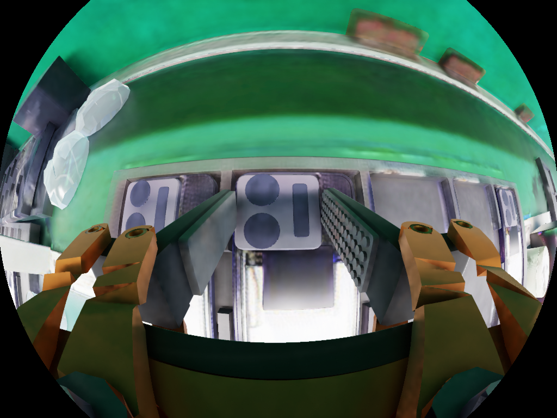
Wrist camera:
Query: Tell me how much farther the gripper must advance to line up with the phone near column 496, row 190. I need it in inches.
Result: 0.6in
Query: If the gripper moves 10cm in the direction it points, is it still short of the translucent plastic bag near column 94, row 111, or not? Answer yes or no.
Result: no
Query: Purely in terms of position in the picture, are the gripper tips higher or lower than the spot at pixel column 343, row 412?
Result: higher
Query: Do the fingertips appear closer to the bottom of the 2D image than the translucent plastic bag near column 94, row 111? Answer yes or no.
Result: yes
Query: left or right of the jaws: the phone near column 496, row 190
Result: right
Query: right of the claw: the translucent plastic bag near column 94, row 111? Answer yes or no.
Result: no
